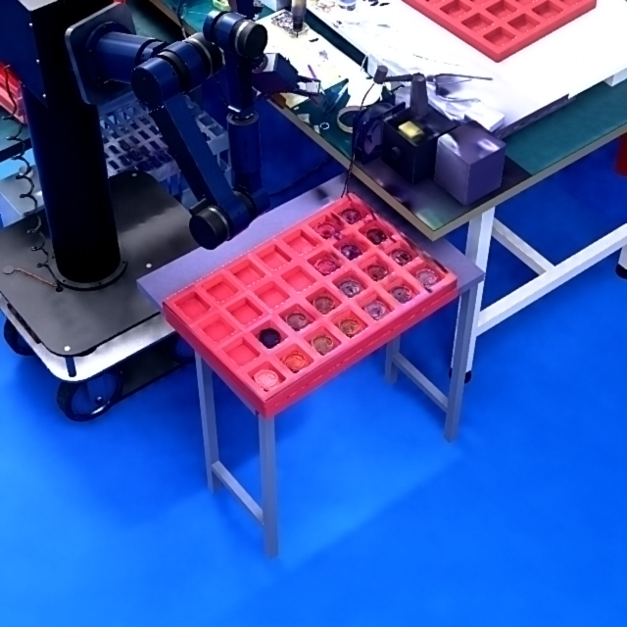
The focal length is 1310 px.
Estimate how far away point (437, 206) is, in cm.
288.1
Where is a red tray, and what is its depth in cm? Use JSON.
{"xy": [283, 285], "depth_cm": 280.1}
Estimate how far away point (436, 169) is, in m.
2.90
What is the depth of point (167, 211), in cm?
339.5
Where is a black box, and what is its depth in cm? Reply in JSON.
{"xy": [396, 151], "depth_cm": 289.2}
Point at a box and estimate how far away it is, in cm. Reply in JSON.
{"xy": [461, 147], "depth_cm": 282.2}
